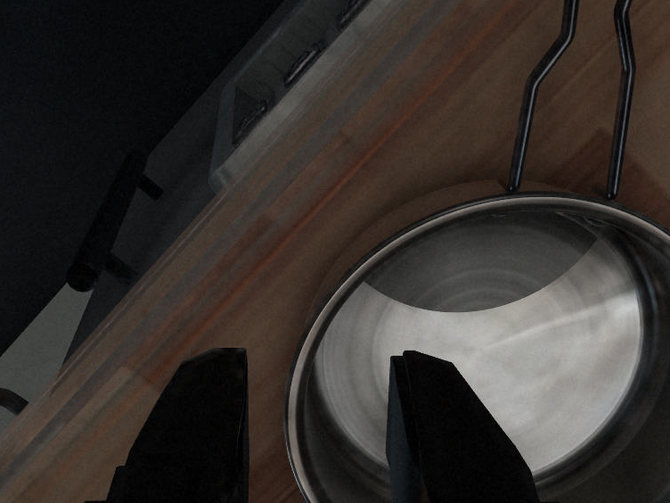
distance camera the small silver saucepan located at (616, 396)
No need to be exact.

Estimated at 22 centimeters.

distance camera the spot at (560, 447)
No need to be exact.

Estimated at 22 centimeters.

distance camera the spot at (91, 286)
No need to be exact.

Estimated at 33 centimeters.

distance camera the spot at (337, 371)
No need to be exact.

Estimated at 21 centimeters.

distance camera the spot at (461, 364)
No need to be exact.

Estimated at 21 centimeters.

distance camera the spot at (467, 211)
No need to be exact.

Estimated at 17 centimeters.

